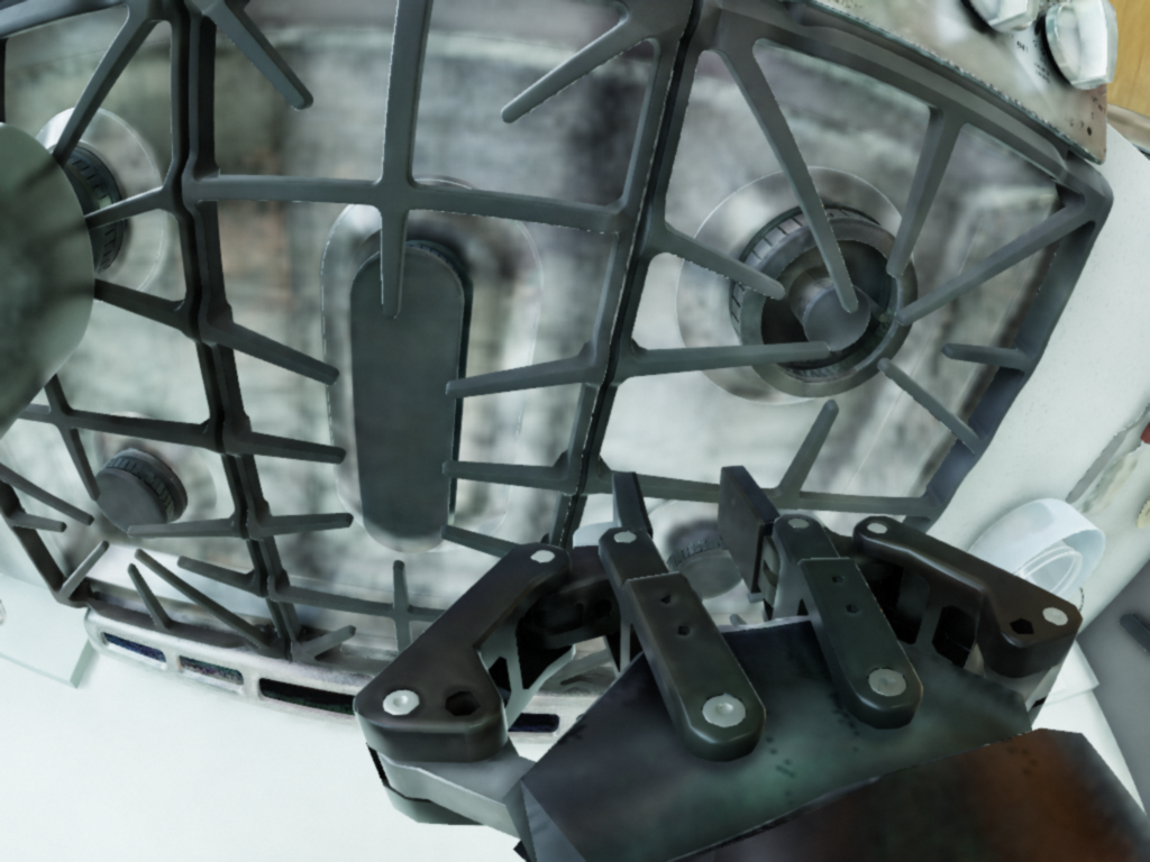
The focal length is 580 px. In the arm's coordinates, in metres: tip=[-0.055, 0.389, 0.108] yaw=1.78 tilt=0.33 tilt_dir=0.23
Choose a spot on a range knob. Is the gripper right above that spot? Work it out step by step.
Range knob: at (1093, 57)
Going straight down, the gripper lands at: (625, 311)
Error right in the image: about 0.255 m
Error up in the image: about 0.166 m
Image right, in the arm's axes = (cos(yaw), sin(yaw)) = (cos(1.78), sin(1.78)) = (-0.208, 0.978)
Image up, in the arm's axes = (-sin(yaw), cos(yaw)) = (-0.978, -0.208)
Move = error right * image right + error up * image up = 0.255 * (-0.208, 0.978) + 0.166 * (-0.978, -0.208) = (-0.215, 0.215) m
New position = tip + move = (-0.055, 0.389) + (-0.215, 0.215) = (-0.270, 0.604) m
Length of the move = sqrt((-0.215)^2 + 0.215^2) = 0.304 m
Lined up (within 0.02 m)? 0.304 >= 0.02, so no
